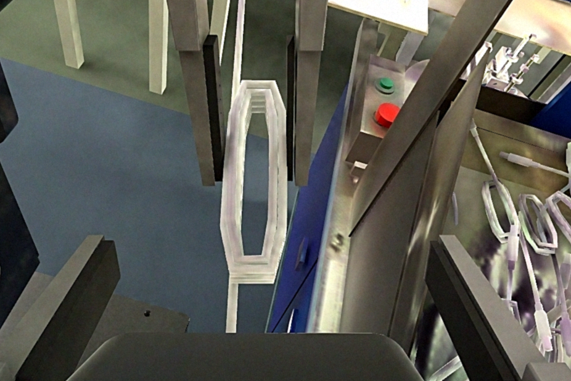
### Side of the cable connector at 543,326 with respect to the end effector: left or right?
Should be right.

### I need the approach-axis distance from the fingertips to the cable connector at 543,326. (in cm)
I'd say 12.0cm.

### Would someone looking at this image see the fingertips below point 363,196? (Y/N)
Y.

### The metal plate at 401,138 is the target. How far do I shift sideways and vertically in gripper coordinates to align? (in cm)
It's 13.3cm to the right and 10.3cm down.

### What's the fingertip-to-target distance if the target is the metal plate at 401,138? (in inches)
roughly 15.8in

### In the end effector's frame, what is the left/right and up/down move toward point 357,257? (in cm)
You'd move 9.4cm to the right and 24.6cm down.

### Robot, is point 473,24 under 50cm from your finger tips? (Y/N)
Y

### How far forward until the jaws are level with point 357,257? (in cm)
Point 357,257: 34.8cm.

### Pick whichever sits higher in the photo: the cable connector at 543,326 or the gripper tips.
In the photo, the gripper tips appear higher than the cable connector at 543,326.

